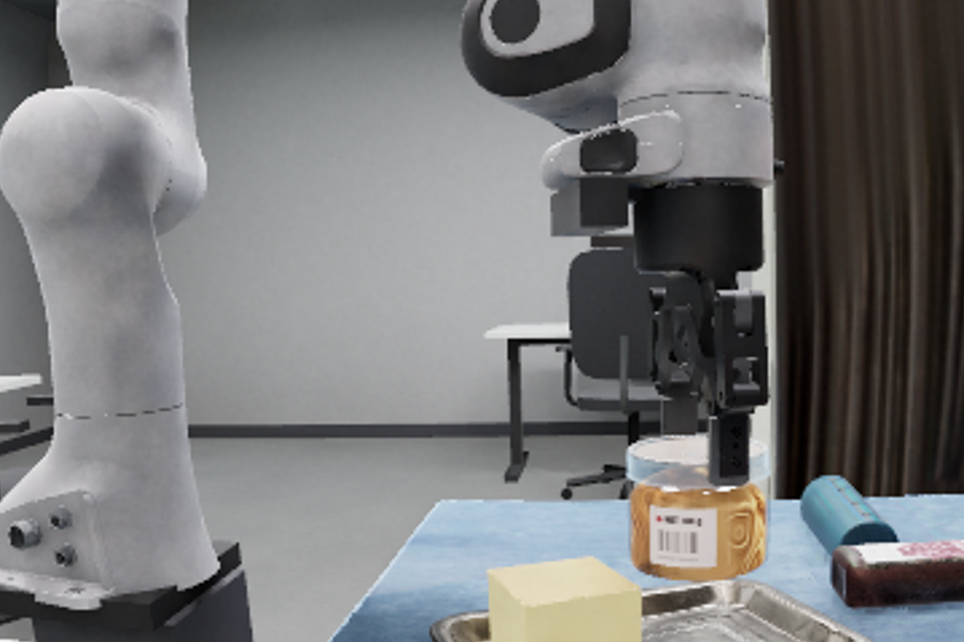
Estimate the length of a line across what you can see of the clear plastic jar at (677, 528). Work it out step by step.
Real span ≈ 7.9 cm
Edge pixels: (628, 530), (767, 527)
Span in pixels = √((767 - 628)² + (530 - 527)²) = 139 px
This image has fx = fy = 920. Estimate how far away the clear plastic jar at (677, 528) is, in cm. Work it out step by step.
Distance = focal length · real span / span in pixels = 920 · 7.9 / 139 = 52.3 cm
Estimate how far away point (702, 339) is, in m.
0.49
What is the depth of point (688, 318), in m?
0.50
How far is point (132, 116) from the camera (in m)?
0.60
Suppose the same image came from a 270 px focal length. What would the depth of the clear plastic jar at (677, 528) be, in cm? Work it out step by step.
Distance = focal length · real span / span in pixels = 270 · 7.9 / 139 = 15.3 cm
